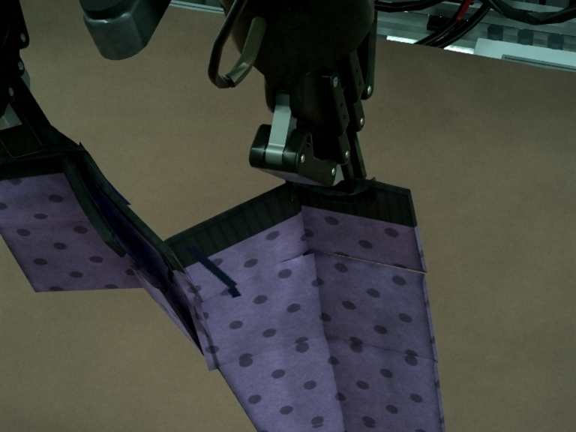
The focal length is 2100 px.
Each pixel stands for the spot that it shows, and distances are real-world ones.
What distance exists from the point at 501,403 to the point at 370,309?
0.35 m

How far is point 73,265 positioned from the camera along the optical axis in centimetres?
129.8

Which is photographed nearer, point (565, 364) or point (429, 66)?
point (565, 364)

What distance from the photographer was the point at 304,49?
1029 mm

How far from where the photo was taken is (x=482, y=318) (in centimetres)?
163.0

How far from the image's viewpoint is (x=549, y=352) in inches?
63.25

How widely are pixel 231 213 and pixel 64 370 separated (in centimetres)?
48.3

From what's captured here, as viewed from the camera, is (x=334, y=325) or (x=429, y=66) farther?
(x=429, y=66)

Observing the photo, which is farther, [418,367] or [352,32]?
[418,367]

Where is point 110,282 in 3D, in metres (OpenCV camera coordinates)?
(-0.111, 0.042, 1.314)

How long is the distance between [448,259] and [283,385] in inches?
15.32

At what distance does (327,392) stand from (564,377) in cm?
32.2

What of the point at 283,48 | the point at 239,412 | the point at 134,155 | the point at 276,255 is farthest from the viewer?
the point at 134,155

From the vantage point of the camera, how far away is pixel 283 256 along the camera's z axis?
1.22m

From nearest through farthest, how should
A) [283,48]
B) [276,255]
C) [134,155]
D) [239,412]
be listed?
[283,48], [276,255], [239,412], [134,155]

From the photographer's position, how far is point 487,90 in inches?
71.27

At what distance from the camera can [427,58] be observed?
1.84 metres

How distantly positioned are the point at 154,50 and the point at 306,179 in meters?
0.80

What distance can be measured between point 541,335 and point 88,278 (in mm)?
447

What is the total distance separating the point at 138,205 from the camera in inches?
67.84

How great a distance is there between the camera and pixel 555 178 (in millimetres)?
1733

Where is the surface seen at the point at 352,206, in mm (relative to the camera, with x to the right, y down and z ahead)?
(36, -5, 1167)

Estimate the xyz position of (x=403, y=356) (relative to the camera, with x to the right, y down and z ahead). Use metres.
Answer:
(0.070, 0.085, 1.273)
